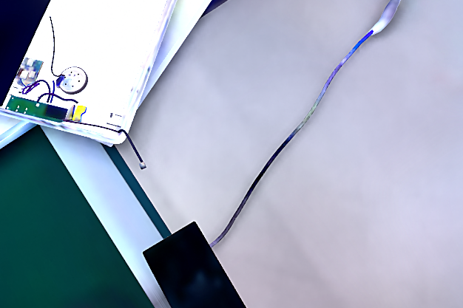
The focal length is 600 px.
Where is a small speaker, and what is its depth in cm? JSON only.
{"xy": [68, 86], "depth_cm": 52.2}
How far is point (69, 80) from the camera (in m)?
0.524
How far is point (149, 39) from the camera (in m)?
0.535
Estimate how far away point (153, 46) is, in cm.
52.9
